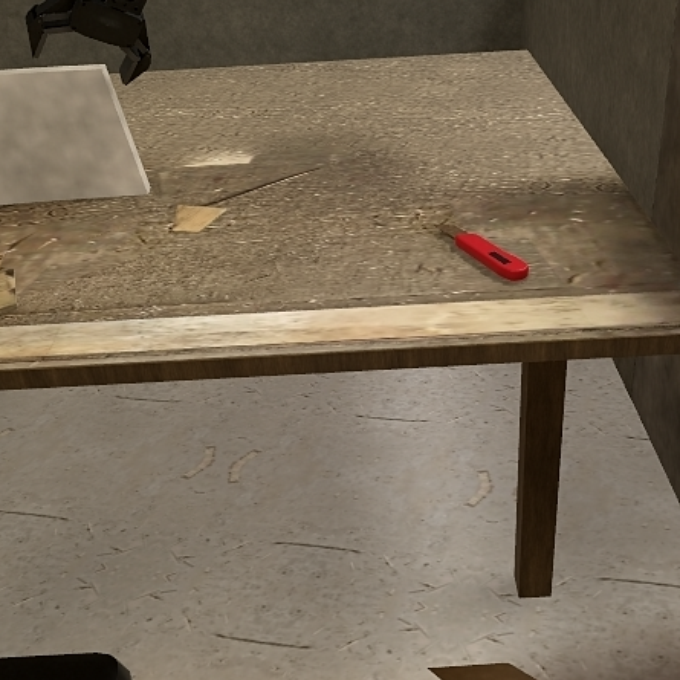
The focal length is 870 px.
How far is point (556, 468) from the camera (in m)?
1.32
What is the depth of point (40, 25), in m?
1.03
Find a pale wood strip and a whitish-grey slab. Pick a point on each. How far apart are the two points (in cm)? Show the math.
Pale wood strip: pixel (171, 338), depth ~ 85.7 cm
Whitish-grey slab: pixel (28, 127), depth ~ 115.5 cm
Offset in the image plane ~ 39.1 cm
Depth offset = 115.5 - 85.7 = 29.8 cm
Straight-line distance = sqrt(offset in the image plane**2 + depth offset**2) = sqrt(39.1**2 + 29.8**2) = 49.2 cm
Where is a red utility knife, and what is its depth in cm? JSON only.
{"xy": [514, 265], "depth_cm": 93.4}
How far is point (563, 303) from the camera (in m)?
0.88
